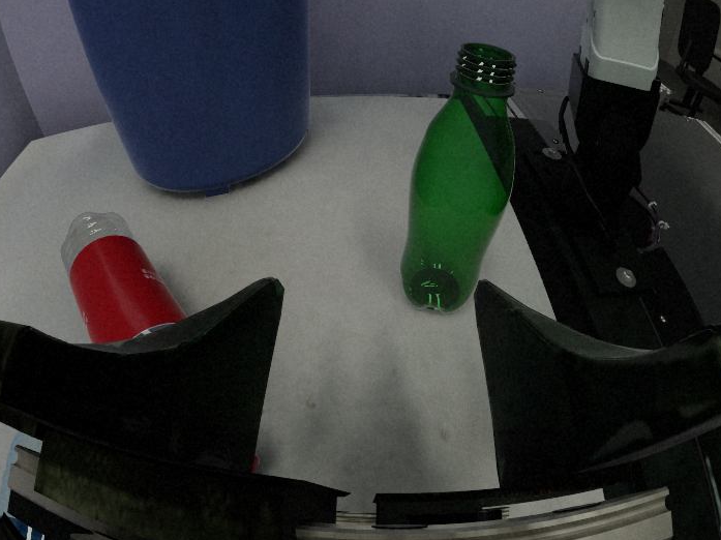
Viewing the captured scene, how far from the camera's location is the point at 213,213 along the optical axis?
0.325 meters

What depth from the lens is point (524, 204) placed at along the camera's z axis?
1.154 ft

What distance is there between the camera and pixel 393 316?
0.260 meters

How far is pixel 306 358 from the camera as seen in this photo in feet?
0.785

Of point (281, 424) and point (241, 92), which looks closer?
point (281, 424)

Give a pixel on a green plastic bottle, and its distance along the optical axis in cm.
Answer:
[456,232], 19.0 cm

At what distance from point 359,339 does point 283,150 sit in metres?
0.200

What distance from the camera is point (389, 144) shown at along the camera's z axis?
0.393 metres

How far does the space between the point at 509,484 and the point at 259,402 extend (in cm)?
8.7

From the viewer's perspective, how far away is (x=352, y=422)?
213 mm

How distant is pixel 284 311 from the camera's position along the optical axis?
0.261 m

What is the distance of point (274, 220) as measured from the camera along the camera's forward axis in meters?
0.318

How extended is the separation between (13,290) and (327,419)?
0.335 metres

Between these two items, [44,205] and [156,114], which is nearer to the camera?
[156,114]

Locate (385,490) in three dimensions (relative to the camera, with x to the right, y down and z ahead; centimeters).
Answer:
(1.3, 12.3, 18.7)

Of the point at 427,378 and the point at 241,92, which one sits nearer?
the point at 427,378

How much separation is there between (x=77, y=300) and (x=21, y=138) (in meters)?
0.535

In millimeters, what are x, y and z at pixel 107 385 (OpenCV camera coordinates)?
(-42, 19, 52)
